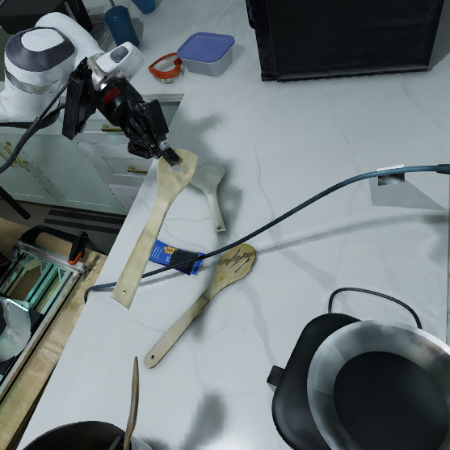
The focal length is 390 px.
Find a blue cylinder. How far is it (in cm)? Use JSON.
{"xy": [121, 22], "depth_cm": 127.3}
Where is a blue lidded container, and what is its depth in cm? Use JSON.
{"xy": [214, 67], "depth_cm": 108.5}
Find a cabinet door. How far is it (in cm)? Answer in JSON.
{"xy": [78, 191], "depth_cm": 197.3}
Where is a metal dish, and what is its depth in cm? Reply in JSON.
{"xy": [420, 342], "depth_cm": 35.8}
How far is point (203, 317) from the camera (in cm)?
72.8
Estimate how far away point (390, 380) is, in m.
0.365
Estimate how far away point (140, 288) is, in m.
0.808
